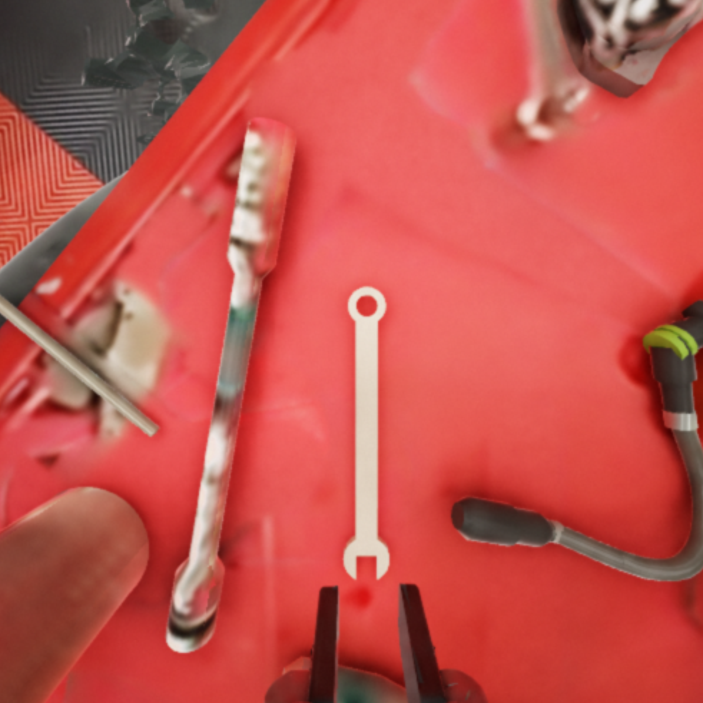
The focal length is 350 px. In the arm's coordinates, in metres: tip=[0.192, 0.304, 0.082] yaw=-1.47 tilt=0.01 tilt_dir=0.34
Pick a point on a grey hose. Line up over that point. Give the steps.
Grey hose: at (689, 566)
Where the gripper would land: (362, 514)
Error right in the image ≈ 0.152 m
Error up in the image ≈ -0.014 m
Image right, in the arm's axes = (cos(yaw), sin(yaw)) = (cos(-1.47), sin(-1.47)) = (0.101, -0.995)
Image up, in the arm's axes = (-sin(yaw), cos(yaw)) = (0.995, 0.101)
Move = error right · image right + error up · image up = 0.152 · (0.101, -0.995) + (-0.014) · (0.995, 0.101) = (0.001, -0.153) m
New position = tip + move = (0.192, 0.304) + (0.001, -0.153) = (0.193, 0.151) m
Length of the move = √(0.001² + (-0.153)²) = 0.153 m
Lined up before moving (within 0.02 m)? 0.153 ≥ 0.02, so no
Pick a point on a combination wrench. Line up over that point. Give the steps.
Combination wrench: at (370, 404)
Where the gripper would land: (362, 514)
Error right in the image ≈ 0.004 m
Error up in the image ≈ 0.057 m
Image right, in the arm's axes = (cos(yaw), sin(yaw)) = (cos(-1.47), sin(-1.47)) = (0.101, -0.995)
Image up, in the arm's axes = (-sin(yaw), cos(yaw)) = (0.995, 0.101)
Move = error right · image right + error up · image up = 0.004 · (0.101, -0.995) + 0.057 · (0.995, 0.101) = (0.057, 0.002) m
New position = tip + move = (0.192, 0.304) + (0.057, 0.002) = (0.249, 0.306) m
Length of the move = √(0.057² + 0.002²) = 0.057 m
Lined up before moving (within 0.02 m)? 0.057 ≥ 0.02, so no
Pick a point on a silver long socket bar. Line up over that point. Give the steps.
Silver long socket bar: at (274, 172)
Where the gripper would land: (362, 514)
Error right in the image ≈ -0.040 m
Error up in the image ≈ 0.168 m
Image right, in the arm's axes = (cos(yaw), sin(yaw)) = (cos(-1.47), sin(-1.47)) = (0.101, -0.995)
Image up, in the arm's axes = (-sin(yaw), cos(yaw)) = (0.995, 0.101)
Move = error right · image right + error up · image up = -0.040 · (0.101, -0.995) + 0.168 · (0.995, 0.101) = (0.163, 0.057) m
New position = tip + move = (0.192, 0.304) + (0.163, 0.057) = (0.355, 0.361) m
Length of the move = √(0.163² + 0.057²) = 0.173 m
Lined up before moving (within 0.02 m)? 0.173 ≥ 0.02, so no
